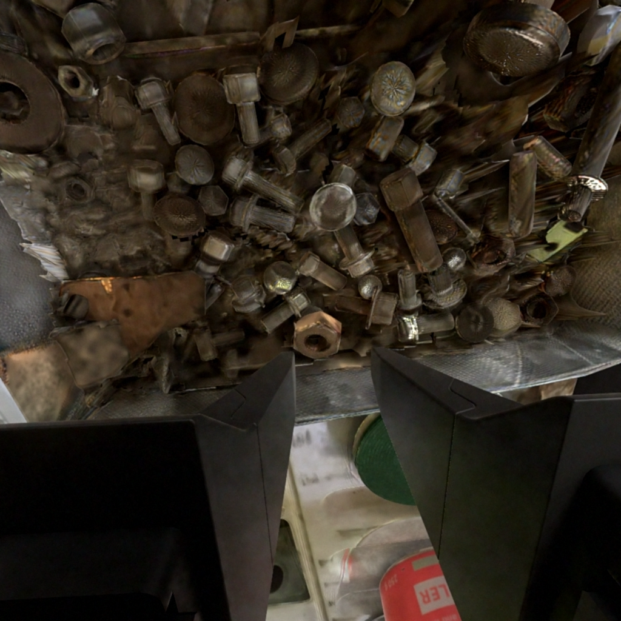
### What's the horizontal offset of the point at (402, 268) from the tool tip in this view?
0.031 m right

### How far is it, along the gripper's heading, from the fingertips to the flat orange-brown scrap?
0.030 m

### Relative to the gripper, where exactly is the large nut at (305, 324): left/right, above/below, ahead/behind?
0.009 m left, 0.005 m up and 0.025 m forward

### how far ahead along the gripper direction is the point at (402, 268)
0.030 m

### Quick one: is the flat orange-brown scrap leftward of the tool tip?
Yes

### I need to point straight at the point at (76, 26). How much left/right, how much up/down?
0.073 m left and 0.099 m up

### Could you tell me the side and height adjustment to line the gripper up with the point at (436, 56)?
0.030 m right and 0.094 m up

### wrist view, fingers at the flat orange-brown scrap, up or down?
Up

